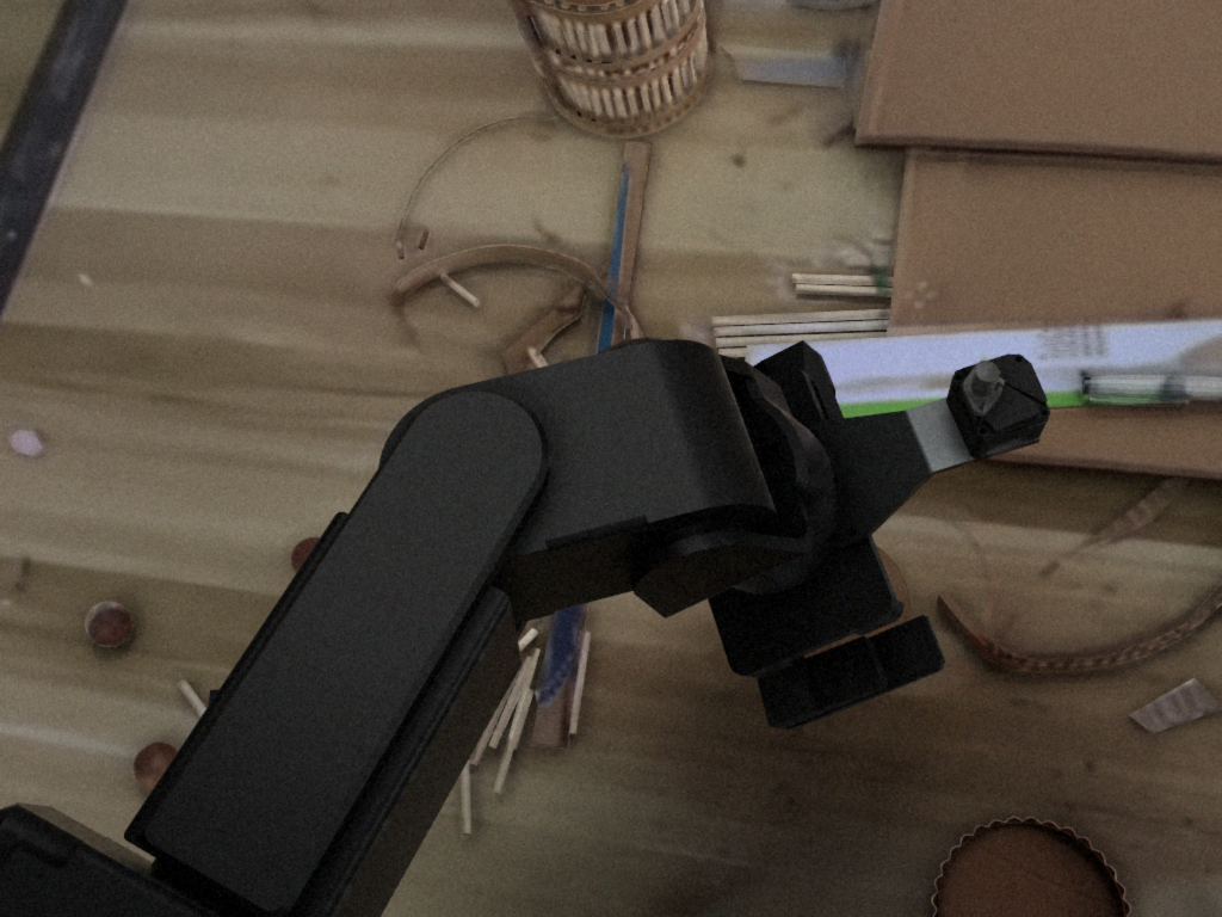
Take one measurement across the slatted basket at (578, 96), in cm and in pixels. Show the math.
Real size ≈ 9.6 cm
Edges: (552, 103), (710, 59)
Size in the image = sqrt((710 - 552)^2 + (103 - 59)^2) = 164 px
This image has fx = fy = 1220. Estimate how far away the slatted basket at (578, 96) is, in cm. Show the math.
Distance from the camera = focal length * real size / size in the image = 1220 * 9.6 / 164 = 71.4 cm
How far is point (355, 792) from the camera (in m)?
0.301
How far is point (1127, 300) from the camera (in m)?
0.592
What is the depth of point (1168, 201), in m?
0.607
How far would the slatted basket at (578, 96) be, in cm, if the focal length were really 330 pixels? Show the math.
Distance from the camera = focal length * real size / size in the image = 330 * 9.6 / 164 = 19.3 cm
